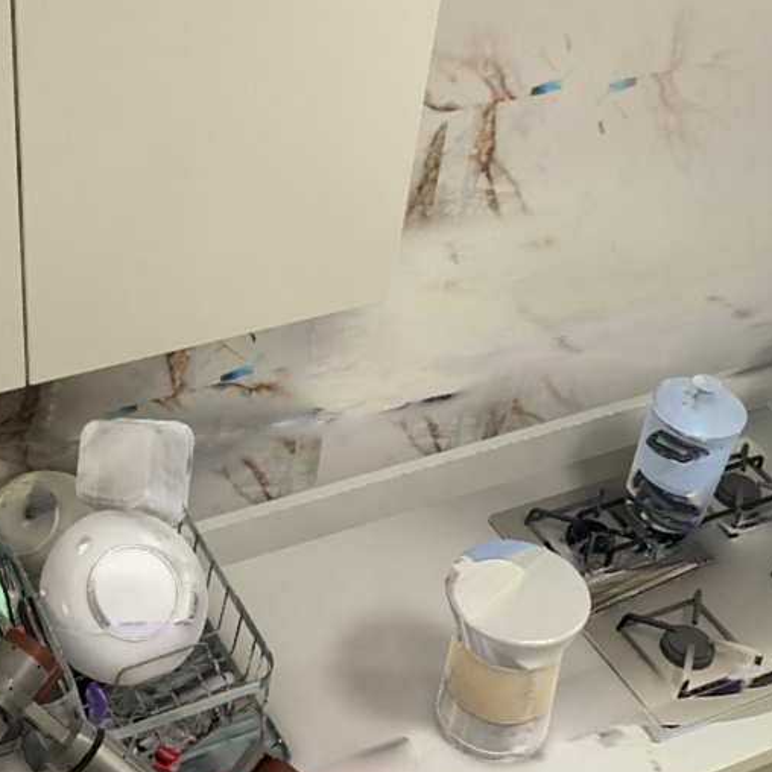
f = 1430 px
**Question:** What's the physical length of the lidded cylindrical container at pixel [696, 436]?
(A) 1.3 ft
(B) 0.9 ft
(C) 1.9 ft
(D) 2.7 ft
**Answer:** B

**Question:** For my lab report, what is the width of the cloudy plastic tub at pixel [107, 461]?
(A) 0.3 ft
(B) 0.1 ft
(C) 0.4 ft
(D) 0.2 ft
**Answer:** C

**Question:** Is the lidded cylindrical container at pixel [696, 436]'s width under 0.8 ft?
(A) Yes
(B) No
**Answer:** A

**Question:** What depth does the camera see the white bowl at pixel [136, 576] at?
(A) 12.5 ft
(B) 6.1 ft
**Answer:** B

**Question:** Ignore everything else; how wide is the white disc at pixel [547, 607]?
(A) 0.6 ft
(B) 0.4 ft
(C) 0.2 ft
(D) 1.0 ft
**Answer:** A

**Question:** How far does the camera sit from the white disc at pixel [547, 607]?
(A) 11.9 ft
(B) 6.3 ft
**Answer:** B

